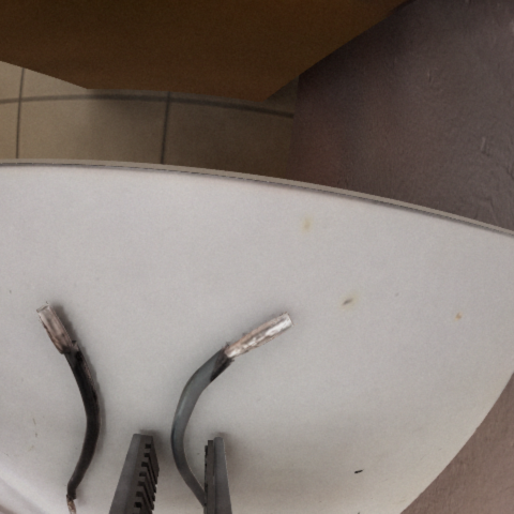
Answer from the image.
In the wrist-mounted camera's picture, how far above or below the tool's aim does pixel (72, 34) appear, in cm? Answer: 24.5 cm up
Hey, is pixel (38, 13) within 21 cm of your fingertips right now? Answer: nope
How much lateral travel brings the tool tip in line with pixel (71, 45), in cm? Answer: 16.6 cm left
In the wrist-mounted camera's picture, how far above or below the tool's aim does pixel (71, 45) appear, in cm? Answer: 24.8 cm up
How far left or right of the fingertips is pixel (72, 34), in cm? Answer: 14.5 cm left
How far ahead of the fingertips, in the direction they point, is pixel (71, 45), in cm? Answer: 32.0 cm
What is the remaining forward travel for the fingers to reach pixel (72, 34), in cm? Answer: 27.5 cm
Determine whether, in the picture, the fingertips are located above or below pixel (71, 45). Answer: below
